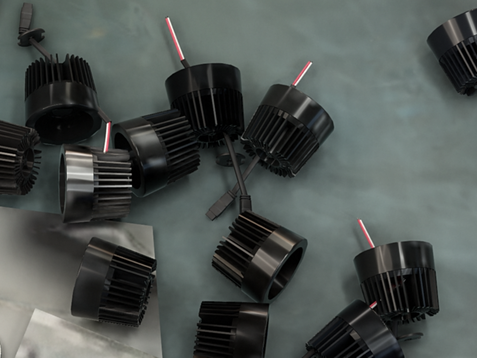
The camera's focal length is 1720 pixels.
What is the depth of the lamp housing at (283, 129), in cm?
132.5
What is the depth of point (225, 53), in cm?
140.7
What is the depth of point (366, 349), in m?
1.244
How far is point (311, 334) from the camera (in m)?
1.304
